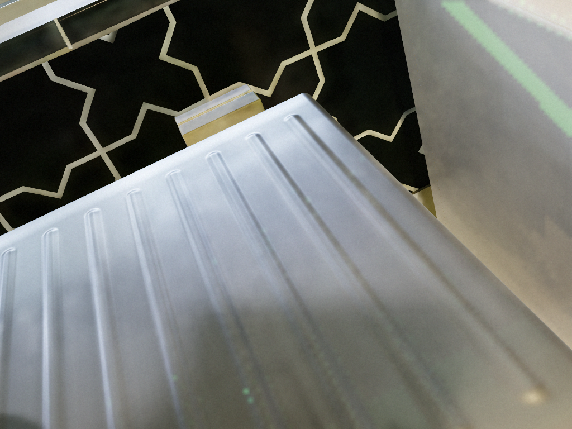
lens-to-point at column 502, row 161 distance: 39 cm
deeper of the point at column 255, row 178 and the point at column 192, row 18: The point at column 192, row 18
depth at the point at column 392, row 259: 26 cm
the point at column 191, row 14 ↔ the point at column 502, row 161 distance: 28 cm
